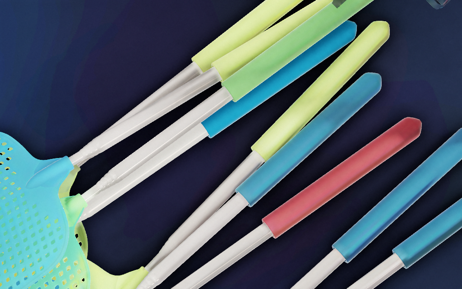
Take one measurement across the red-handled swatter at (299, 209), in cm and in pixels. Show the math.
Actual span ≈ 1.2 cm
Opposite edges: (291, 198), (304, 217)
Apparent span = sqrt((304 - 291)^2 + (217 - 198)^2) = 23 px
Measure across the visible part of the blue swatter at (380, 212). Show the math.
Actual span ≈ 1.2 cm
Opposite edges: (374, 206), (390, 224)
Apparent span = sqrt((390 - 374)^2 + (224 - 206)^2) = 24 px
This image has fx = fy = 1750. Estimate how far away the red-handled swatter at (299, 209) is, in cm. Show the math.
Distance from the camera = focal length * actual span / apparent span = 1750 * 1.2 / 23 = 91.3 cm
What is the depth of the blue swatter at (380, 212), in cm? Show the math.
Distance from the camera = focal length * actual span / apparent span = 1750 * 1.2 / 24 = 87.5 cm
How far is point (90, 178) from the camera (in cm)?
89.0
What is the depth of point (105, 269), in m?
0.883
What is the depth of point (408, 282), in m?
0.882
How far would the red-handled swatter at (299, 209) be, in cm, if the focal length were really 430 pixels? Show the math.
Distance from the camera = focal length * actual span / apparent span = 430 * 1.2 / 23 = 22.4 cm
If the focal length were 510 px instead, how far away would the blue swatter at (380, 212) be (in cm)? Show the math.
Distance from the camera = focal length * actual span / apparent span = 510 * 1.2 / 24 = 25.5 cm
